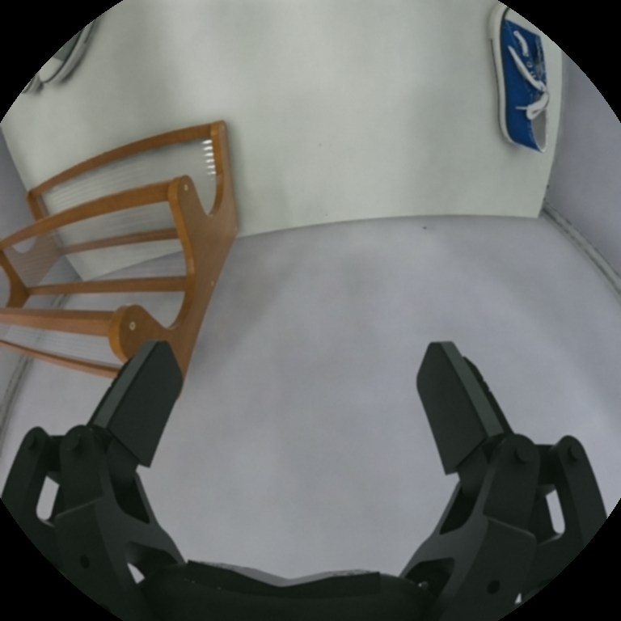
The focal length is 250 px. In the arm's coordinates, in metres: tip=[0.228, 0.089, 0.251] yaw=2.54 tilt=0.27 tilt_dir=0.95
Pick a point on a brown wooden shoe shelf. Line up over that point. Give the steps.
Brown wooden shoe shelf: at (137, 196)
Going straight down, the gripper lands at: (307, 146)
Offset right in the picture ≈ -0.170 m
Offset up in the picture ≈ 0.005 m, ignoring height (the point only appears below the landing spot because of the viewpoint)
Picture right, in the arm's axes = (cos(yaw), sin(yaw)) = (cos(2.54), sin(2.54)) = (-0.824, 0.566)
Picture up, in the arm's axes = (-sin(yaw), cos(yaw)) = (-0.566, -0.824)
Move = offset right · picture right + offset up · picture up = -0.170 · (-0.824, 0.566) + 0.005 · (-0.566, -0.824) = (0.137, -0.100) m
Goal = tip + move = (0.228, 0.089) + (0.137, -0.100) = (0.365, -0.011) m
Length of the move = √(0.137² + (-0.100)²) = 0.170 m
Lined up to begin with (within 0.02 m)? 0.170 ≥ 0.02, so no
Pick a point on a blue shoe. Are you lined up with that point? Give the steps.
Blue shoe: at (525, 126)
Going straight down, the gripper lands at: (307, 146)
Offset right in the picture ≈ 0.304 m
Offset up in the picture ≈ 0.102 m
Picture right, in the arm's axes = (cos(yaw), sin(yaw)) = (cos(2.54), sin(2.54)) = (-0.824, 0.566)
Picture up, in the arm's axes = (-sin(yaw), cos(yaw)) = (-0.566, -0.824)
Move = offset right · picture right + offset up · picture up = 0.304 · (-0.824, 0.566) + 0.102 · (-0.566, -0.824) = (-0.308, 0.088) m
Goal = tip + move = (0.228, 0.089) + (-0.308, 0.088) = (-0.080, 0.177) m
Length of the move = √((-0.308)² + 0.088²) = 0.320 m
Lined up (within 0.02 m)? 0.320 ≥ 0.02, so no
